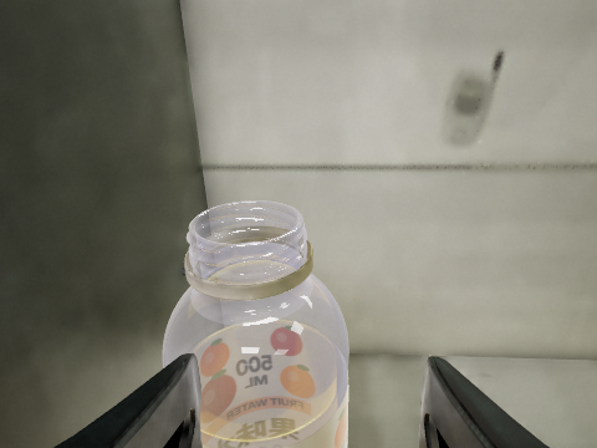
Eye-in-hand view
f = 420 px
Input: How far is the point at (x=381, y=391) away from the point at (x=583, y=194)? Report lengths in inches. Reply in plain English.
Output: Close to 7.8 inches.
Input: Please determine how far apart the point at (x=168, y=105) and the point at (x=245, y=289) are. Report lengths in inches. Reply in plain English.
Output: roughly 6.4 inches
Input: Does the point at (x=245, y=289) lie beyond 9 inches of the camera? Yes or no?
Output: No
